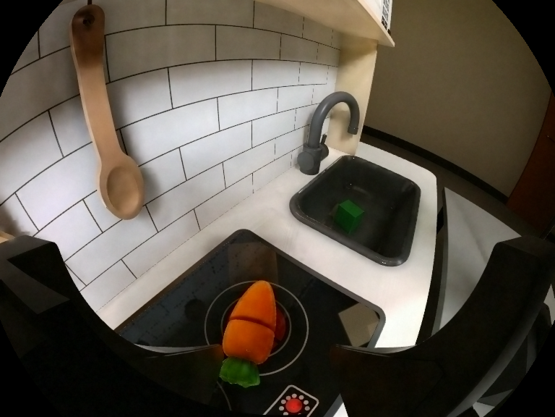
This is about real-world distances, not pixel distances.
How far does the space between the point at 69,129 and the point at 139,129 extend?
59 mm

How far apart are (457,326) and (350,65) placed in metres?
0.429

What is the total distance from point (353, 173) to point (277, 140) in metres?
0.208

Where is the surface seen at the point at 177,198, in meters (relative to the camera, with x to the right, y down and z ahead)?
(-0.102, -0.010, 0.193)

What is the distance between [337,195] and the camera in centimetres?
40.2

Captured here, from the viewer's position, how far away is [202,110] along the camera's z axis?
0.170 meters

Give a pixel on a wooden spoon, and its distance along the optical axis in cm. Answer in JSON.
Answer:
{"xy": [128, 200], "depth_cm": 12.3}

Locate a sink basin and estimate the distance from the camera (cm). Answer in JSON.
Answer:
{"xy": [368, 188], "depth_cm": 41.0}

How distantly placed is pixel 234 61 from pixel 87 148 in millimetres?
155

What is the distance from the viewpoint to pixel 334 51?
0.964 ft

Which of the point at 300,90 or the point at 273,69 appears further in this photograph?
the point at 300,90

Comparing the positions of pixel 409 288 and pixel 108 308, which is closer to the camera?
pixel 108 308

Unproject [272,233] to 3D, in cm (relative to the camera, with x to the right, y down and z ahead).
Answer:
(-0.6, 3.0, 24.4)

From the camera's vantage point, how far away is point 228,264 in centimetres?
20.3

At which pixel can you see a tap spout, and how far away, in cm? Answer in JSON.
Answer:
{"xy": [334, 97], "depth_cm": 28.2}

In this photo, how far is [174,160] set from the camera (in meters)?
0.171

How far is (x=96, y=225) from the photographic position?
12.5 cm

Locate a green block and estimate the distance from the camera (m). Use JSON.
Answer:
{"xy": [354, 213], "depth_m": 0.309}

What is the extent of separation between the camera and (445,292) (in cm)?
28.8

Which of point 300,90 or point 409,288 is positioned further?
point 300,90

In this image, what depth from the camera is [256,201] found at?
0.943 feet
